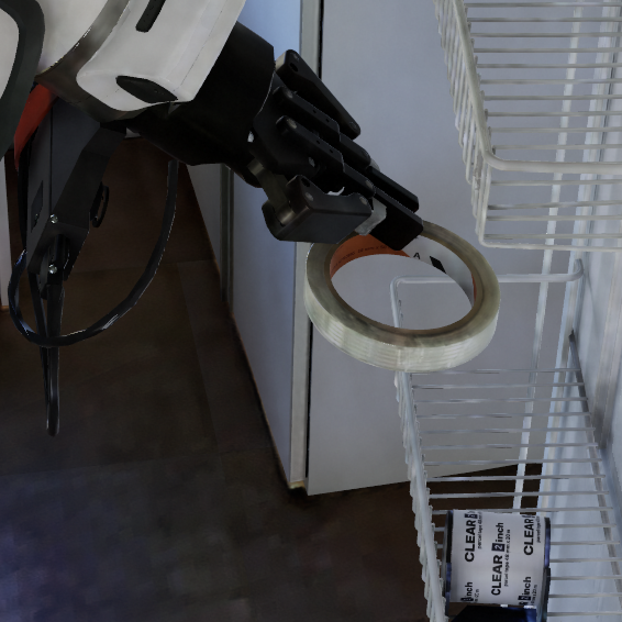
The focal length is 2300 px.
- So how far away from us is point (295, 243) in this picture?
- 2.16 m
- Could you estimate how far point (69, 586) is from the camera?
- 2.28 m
- Of point (306, 198) and point (82, 273), is the latter farther from the camera?
- yes
- Quick one: depth of point (30, 510)?
- 2.35 m
- What is the depth value of point (181, 530)?
- 2.34 m
- Any idea how far point (82, 273) is from point (30, 510)?
- 0.37 m
